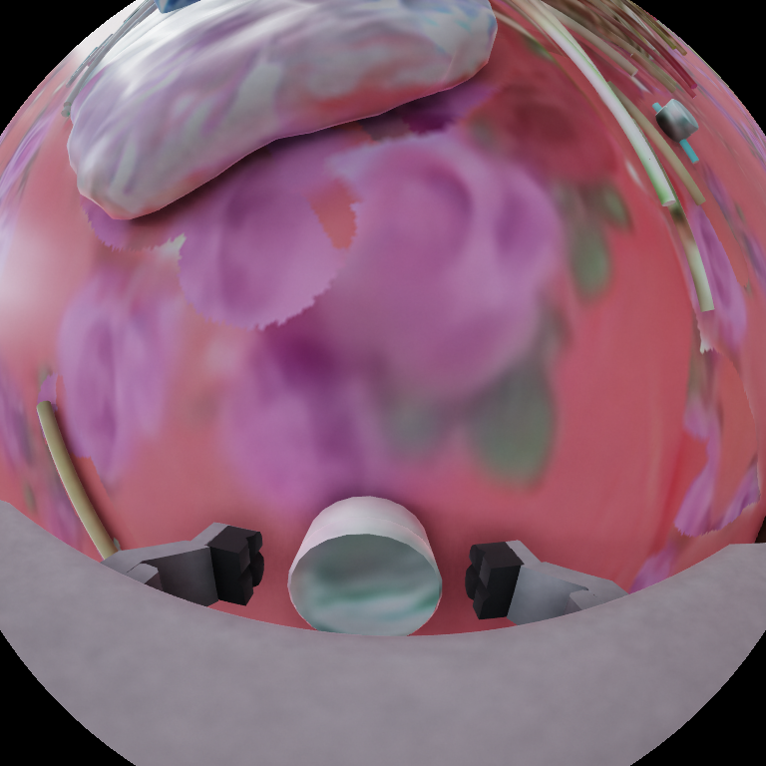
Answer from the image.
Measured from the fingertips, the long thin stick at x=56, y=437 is 15 centimeters away.
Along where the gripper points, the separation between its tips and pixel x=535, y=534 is 1 centimeter.
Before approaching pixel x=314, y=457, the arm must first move 2 centimeters to the left and 3 centimeters up.
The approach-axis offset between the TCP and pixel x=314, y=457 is 1 centimeter.
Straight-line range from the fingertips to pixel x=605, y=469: 9 centimeters.
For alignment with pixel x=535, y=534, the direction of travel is right.
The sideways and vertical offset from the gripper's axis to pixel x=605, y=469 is 9 centimeters to the right and 2 centimeters up.
